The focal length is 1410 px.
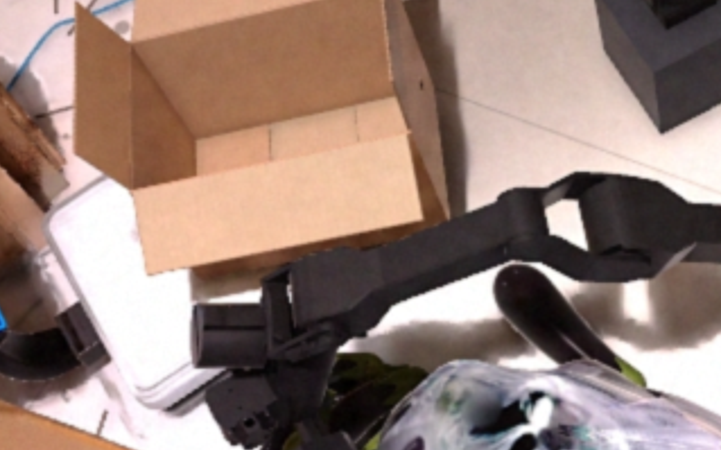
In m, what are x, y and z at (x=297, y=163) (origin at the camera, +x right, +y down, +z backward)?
(-0.062, -0.059, -1.382)

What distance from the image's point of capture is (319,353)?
122.6 cm

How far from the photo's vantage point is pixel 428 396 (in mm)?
1313

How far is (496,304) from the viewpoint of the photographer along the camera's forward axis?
5.179 ft

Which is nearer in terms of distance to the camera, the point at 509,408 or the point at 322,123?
the point at 509,408

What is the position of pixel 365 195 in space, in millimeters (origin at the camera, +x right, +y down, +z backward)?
(4, -28, -1367)

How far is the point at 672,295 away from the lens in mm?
1529

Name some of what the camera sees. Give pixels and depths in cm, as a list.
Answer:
- brown cardboard box [292, 68]: 156.8 cm

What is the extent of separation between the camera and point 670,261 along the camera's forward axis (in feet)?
3.725

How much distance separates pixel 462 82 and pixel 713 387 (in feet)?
1.629

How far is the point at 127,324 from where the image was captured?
158.1cm

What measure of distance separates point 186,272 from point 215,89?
208 mm

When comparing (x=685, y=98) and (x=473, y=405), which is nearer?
(x=473, y=405)

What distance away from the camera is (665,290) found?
1.534 meters

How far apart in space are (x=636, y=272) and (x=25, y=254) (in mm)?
893

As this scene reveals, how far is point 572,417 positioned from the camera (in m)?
1.241

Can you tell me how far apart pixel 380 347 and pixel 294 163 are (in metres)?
0.299

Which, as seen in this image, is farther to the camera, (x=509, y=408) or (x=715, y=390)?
(x=715, y=390)
